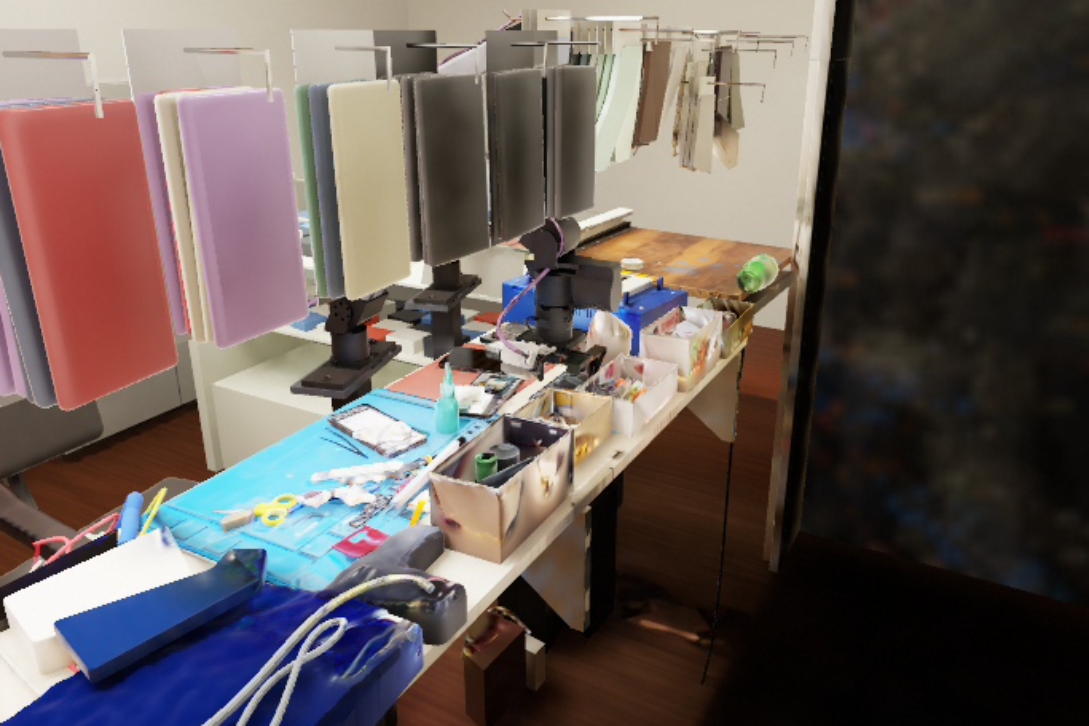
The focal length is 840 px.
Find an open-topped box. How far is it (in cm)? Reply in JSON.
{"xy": [495, 516], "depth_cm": 91.8}
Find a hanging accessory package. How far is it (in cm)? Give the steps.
Pixel: (702, 106)
Opposite edges: (695, 172), (699, 76)
Size in the image = √((699 − 695)² + (172 − 76)²) = 96 px
True size ≈ 16.6 cm
Distance = focal length × true size / size in the image = 840 × 16.6 / 96 = 145.3 cm
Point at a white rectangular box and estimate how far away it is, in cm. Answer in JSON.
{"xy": [55, 626], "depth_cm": 76.6}
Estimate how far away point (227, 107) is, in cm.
52.8
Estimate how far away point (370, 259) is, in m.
0.667
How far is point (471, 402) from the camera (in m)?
1.303
